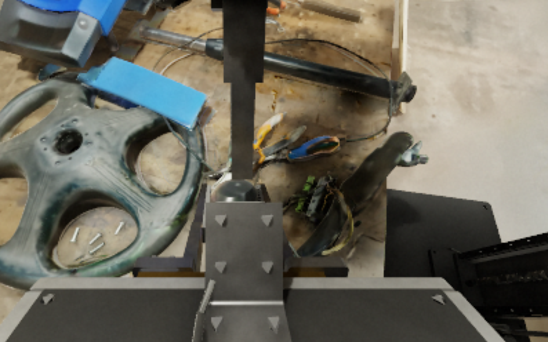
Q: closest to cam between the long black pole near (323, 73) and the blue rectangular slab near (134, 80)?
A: blue rectangular slab
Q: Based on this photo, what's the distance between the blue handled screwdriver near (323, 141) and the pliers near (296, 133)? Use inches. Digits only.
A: 2.0
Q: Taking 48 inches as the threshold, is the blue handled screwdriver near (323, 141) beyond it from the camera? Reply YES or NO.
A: NO.
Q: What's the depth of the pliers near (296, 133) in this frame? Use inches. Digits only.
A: 21.1
